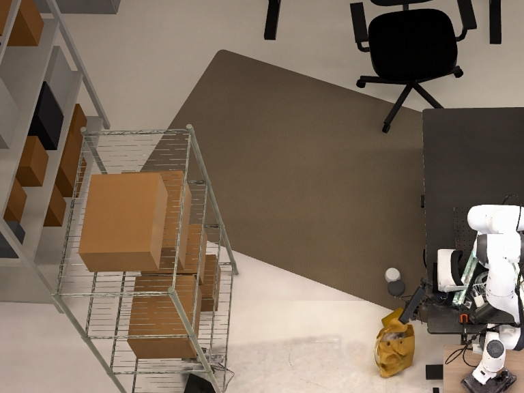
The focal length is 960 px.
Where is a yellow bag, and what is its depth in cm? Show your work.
Location: (396, 341)
Endpoints: (374, 347), (414, 347)
Span in the image = 414 - 374 = 40 px
Real span: about 20.7 cm
Depth = focal length * real span / span in the image = 960 * 20.7 / 40 = 496.8 cm
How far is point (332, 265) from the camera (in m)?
5.178
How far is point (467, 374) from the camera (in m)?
4.075
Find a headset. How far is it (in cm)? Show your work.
Location: (447, 283)
Endpoints: (449, 249), (452, 291)
Span in the image = sqrt((452 - 449)^2 + (291 - 249)^2) = 42 px
Real span: about 18.9 cm
Depth = focal length * real span / span in the image = 960 * 18.9 / 42 = 432.0 cm
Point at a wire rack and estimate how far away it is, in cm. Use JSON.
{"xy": [138, 232], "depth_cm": 362.0}
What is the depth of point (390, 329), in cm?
471.2
